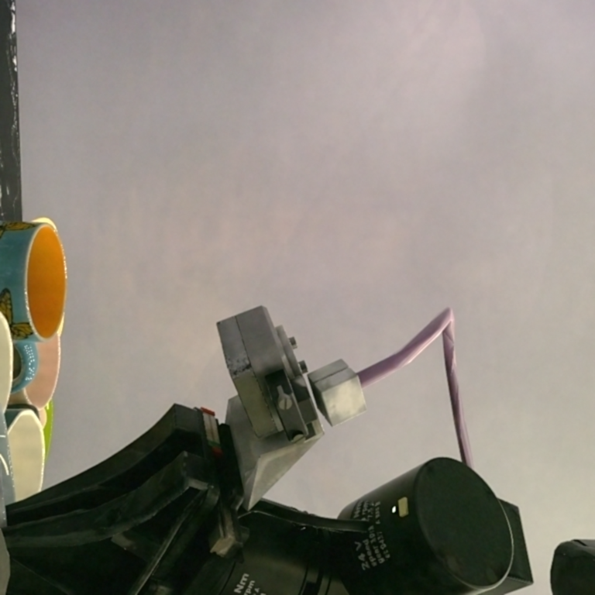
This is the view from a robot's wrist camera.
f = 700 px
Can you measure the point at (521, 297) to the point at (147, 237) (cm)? Around 47.4 centimetres
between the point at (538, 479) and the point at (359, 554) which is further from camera The point at (538, 479)
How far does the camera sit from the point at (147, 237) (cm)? Around 86.9 centimetres
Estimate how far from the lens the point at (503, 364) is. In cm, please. Around 88.7 centimetres
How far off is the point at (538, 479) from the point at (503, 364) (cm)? Around 16.1 centimetres
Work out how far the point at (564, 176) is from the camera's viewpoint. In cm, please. Around 85.3 centimetres
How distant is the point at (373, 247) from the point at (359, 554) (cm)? Around 59.6 centimetres
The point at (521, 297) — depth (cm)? Around 87.5 centimetres
